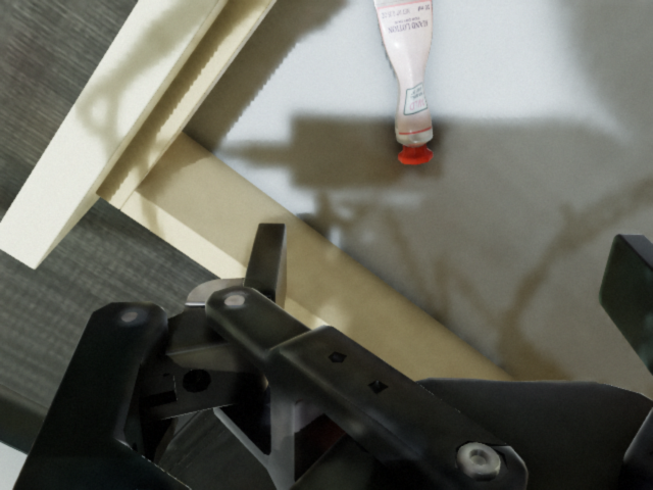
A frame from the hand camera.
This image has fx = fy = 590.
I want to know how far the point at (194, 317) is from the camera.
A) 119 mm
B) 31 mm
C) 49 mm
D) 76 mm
A

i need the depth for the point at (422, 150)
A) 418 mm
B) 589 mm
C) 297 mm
C

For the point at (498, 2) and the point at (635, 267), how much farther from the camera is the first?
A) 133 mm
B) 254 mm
A

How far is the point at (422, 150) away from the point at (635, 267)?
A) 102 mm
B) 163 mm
B

